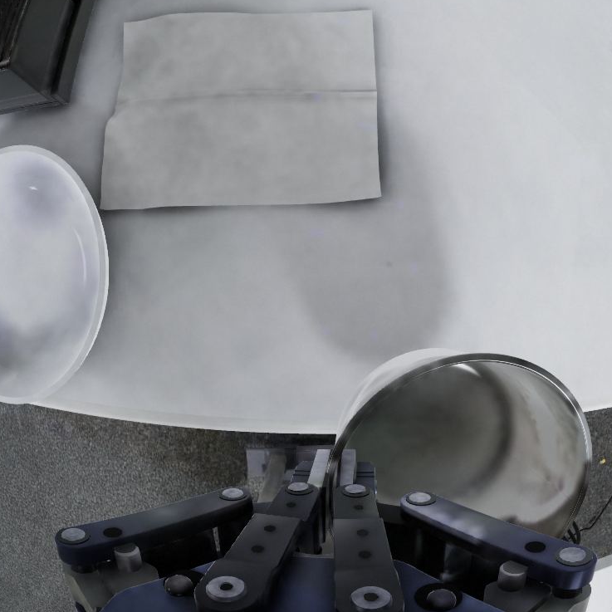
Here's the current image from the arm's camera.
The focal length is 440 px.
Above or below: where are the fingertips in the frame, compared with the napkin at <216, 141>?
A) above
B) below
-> B
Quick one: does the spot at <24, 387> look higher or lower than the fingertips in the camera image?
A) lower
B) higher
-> B
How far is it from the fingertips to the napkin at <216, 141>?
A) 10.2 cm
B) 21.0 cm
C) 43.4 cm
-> B
